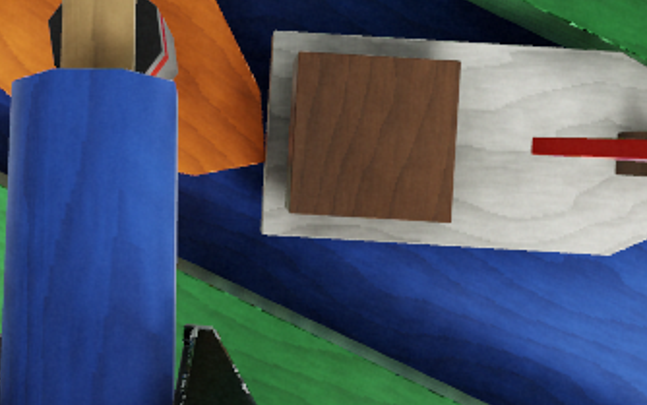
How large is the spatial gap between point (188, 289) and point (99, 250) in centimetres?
9.1

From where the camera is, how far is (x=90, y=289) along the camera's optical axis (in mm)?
110

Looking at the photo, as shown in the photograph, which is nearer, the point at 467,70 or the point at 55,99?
the point at 55,99

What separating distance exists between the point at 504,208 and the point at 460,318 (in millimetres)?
30

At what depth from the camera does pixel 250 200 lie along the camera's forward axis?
0.723 ft

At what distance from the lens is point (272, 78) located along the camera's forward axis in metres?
0.20

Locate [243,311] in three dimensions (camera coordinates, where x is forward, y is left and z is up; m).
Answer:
(0.201, 0.015, -0.020)

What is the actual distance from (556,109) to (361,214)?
0.149ft

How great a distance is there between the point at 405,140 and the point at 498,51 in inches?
1.20

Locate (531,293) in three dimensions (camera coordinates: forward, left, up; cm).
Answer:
(22.6, -4.2, -1.8)

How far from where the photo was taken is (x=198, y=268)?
21.7cm

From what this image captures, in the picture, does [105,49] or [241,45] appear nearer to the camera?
[105,49]

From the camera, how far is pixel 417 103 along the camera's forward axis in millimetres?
188

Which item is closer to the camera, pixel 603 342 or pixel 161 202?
pixel 161 202

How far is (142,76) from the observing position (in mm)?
115

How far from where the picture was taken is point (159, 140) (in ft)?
0.38

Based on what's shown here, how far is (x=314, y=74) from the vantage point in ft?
0.61
